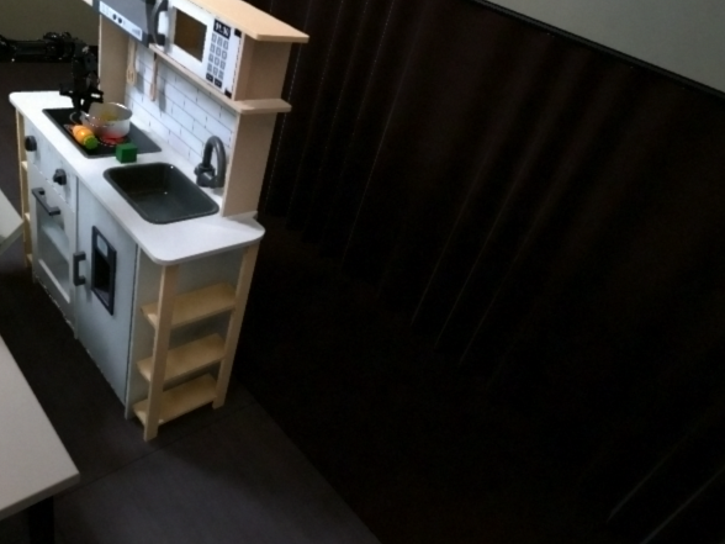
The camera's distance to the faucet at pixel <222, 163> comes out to one hundred fifteen centimetres.
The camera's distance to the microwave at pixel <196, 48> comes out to one hundred eight centimetres.
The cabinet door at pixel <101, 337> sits one hundred thirty-three centimetres from the camera.
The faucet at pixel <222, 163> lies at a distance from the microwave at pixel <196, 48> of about twenty-three centimetres.
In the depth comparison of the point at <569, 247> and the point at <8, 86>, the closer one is the point at <569, 247>.
